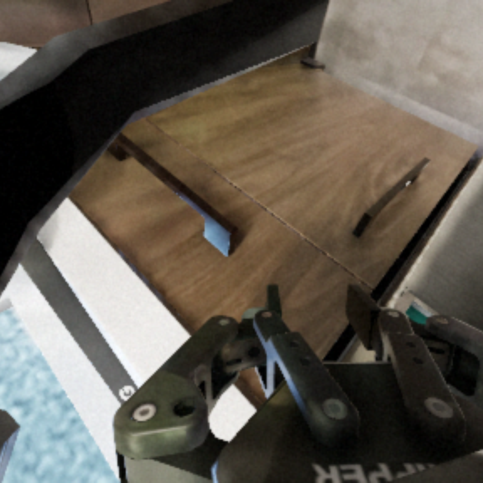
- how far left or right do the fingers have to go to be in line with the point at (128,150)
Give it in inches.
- left 6.8 inches
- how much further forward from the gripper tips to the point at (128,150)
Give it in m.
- 0.156 meters
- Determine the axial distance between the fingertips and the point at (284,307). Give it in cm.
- 6.2 centimeters
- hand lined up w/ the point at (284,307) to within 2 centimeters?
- no
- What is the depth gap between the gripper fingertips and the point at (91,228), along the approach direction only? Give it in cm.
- 8.1 centimeters
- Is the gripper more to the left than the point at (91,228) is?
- no
